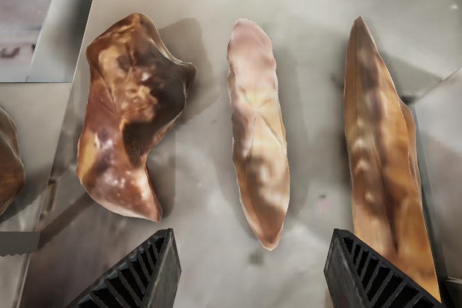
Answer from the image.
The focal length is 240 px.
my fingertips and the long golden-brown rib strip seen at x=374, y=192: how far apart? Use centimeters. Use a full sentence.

From the fingertips, the distance to the long golden-brown rib strip seen at x=374, y=192 comes to 10.5 cm.

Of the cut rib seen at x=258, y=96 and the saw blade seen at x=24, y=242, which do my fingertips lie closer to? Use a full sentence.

Looking at the cut rib seen at x=258, y=96 and the saw blade seen at x=24, y=242, the one closer to the robot's fingers is the cut rib.

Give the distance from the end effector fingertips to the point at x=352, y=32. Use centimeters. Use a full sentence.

The separation between the fingertips and the point at x=352, y=32 measures 20.0 cm.

